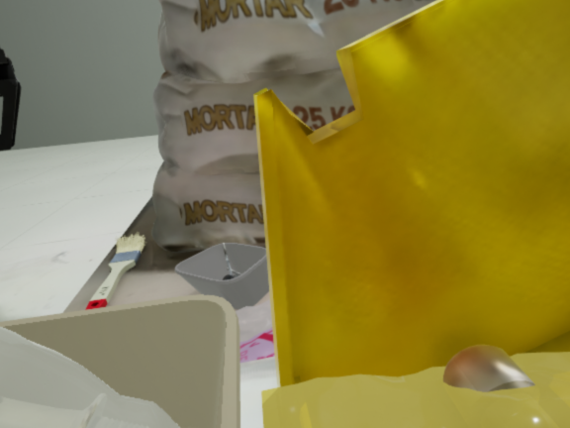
(1) Can you tell how much farther the camera is from the paintbrush seen at (135,247) than from the beige plastic tray seen at (154,367)?
Solution: 394 mm
(2) Give me the range from the camera to the spot at pixel (365,266).
Solution: 102 mm
(3) What's the depth to the spot at pixel (454,83)?
Solution: 88 mm
(4) From where this photo was taken, how far away is the spot at pixel (446,376)?
Solution: 104 mm
(5) So how far away from us is the spot at pixel (296,261) in this picture?
Solution: 98 mm
